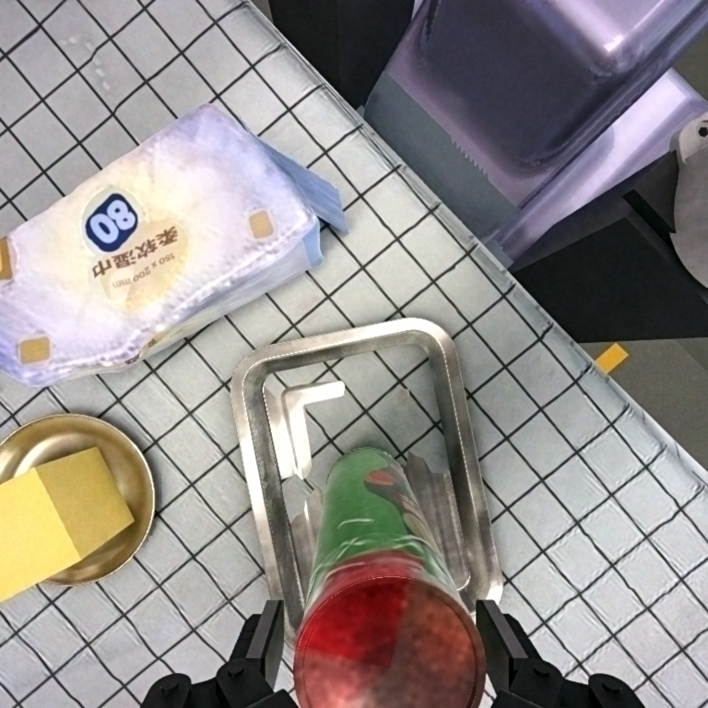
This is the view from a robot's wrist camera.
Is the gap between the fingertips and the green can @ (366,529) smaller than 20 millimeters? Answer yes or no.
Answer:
No.
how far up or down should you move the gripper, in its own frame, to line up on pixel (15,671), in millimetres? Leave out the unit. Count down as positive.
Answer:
+149
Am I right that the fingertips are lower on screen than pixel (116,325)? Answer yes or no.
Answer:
Yes.
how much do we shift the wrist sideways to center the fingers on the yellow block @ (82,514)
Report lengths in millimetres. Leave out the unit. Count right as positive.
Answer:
-203
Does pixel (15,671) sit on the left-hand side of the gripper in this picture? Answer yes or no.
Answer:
Yes.
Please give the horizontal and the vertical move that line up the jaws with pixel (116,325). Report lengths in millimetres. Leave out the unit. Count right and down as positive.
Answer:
[-155, -131]
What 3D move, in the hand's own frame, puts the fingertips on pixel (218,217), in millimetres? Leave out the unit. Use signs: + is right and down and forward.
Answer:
[-91, -195, +66]
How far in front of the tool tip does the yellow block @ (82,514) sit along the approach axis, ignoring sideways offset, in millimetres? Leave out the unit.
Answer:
116
